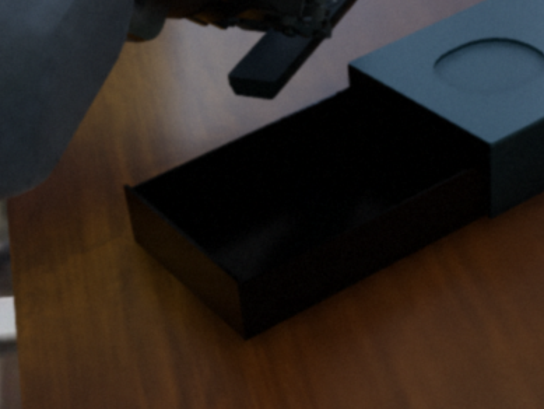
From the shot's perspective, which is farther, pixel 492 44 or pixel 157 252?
pixel 492 44

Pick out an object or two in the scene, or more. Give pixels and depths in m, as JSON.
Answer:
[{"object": "black remote control", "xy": [263, 65], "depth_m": 0.906}, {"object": "blue box", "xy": [372, 158], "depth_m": 0.956}]

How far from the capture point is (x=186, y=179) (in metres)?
0.91

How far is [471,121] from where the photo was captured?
2.882 feet

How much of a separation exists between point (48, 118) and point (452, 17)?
1.788ft

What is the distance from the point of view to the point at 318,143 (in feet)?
3.17

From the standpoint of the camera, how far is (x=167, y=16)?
76.4cm

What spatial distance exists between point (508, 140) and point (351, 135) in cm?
15.1

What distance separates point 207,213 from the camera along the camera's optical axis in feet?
3.03

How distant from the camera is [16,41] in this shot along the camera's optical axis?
491mm

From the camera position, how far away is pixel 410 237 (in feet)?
2.81

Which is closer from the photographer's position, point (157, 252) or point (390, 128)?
point (157, 252)

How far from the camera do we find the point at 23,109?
1.605 feet

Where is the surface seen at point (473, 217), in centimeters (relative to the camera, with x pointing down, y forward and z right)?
(0.9, 88.5, 13.1)

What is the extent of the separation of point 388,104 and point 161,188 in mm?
194

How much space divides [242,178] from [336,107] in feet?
0.28

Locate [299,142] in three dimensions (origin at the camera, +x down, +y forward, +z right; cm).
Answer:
(-4.4, 95.6, 2.0)

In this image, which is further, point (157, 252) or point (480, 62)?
point (480, 62)
